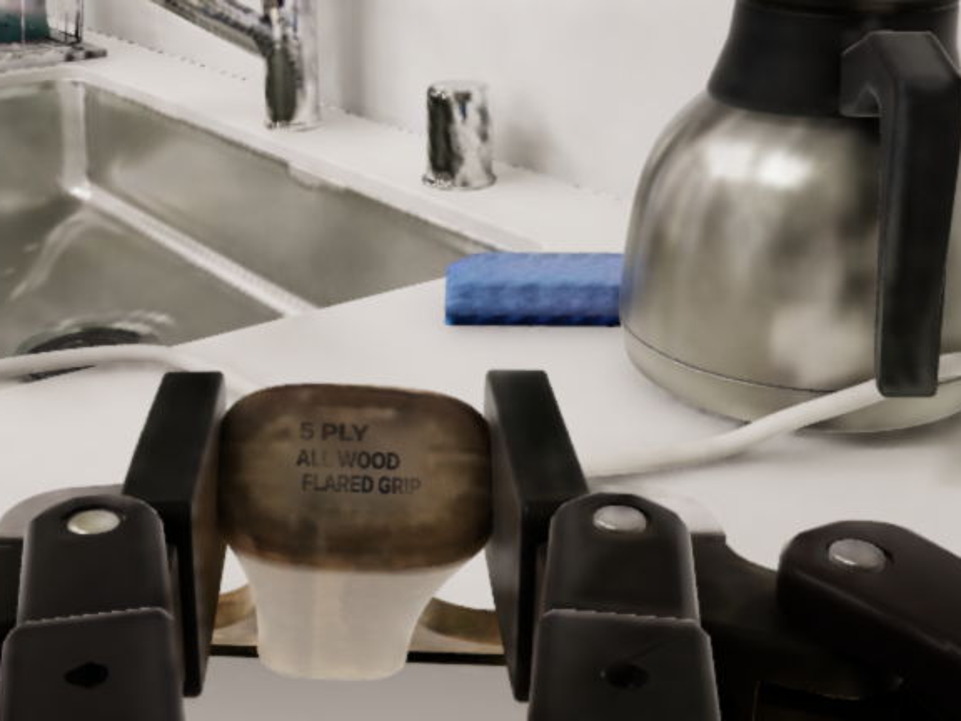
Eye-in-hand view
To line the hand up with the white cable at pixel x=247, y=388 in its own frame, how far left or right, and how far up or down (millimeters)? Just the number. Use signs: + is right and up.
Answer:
[-47, -156]
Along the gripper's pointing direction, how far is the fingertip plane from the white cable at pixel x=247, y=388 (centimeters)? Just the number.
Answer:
40.4
